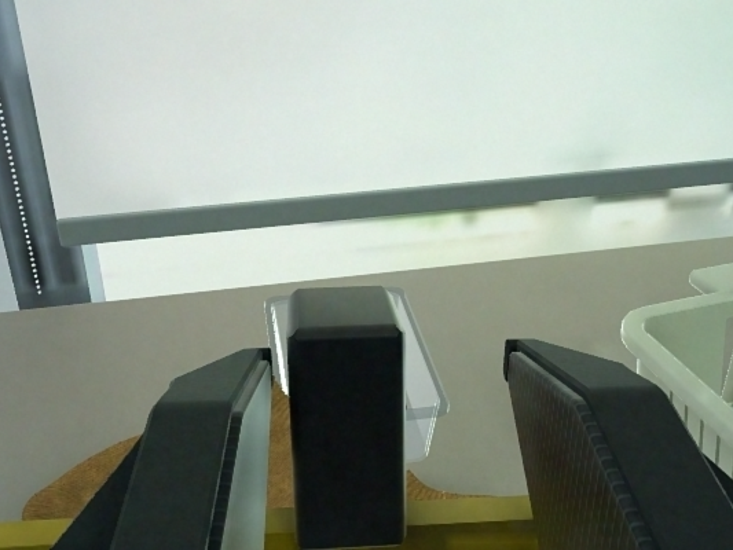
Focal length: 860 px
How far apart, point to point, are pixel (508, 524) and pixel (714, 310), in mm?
approximately 343 mm
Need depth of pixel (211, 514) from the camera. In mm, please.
approximately 67 mm
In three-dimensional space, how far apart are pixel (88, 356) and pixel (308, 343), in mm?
approximately 495 mm
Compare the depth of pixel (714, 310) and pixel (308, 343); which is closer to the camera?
pixel (308, 343)
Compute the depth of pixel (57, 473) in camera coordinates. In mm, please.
approximately 465 mm
